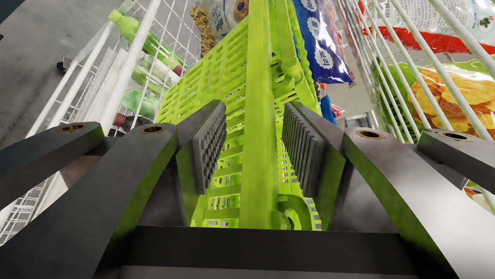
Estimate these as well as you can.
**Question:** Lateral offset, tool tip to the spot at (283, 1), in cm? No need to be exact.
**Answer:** 2 cm right

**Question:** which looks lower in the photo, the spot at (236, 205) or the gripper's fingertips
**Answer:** the spot at (236, 205)

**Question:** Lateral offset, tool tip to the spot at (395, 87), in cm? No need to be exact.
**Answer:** 13 cm right

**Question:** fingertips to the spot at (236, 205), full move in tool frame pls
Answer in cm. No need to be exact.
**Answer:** 3 cm left, 21 cm down and 15 cm forward

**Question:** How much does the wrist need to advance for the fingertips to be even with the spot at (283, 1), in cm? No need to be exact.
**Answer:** 6 cm

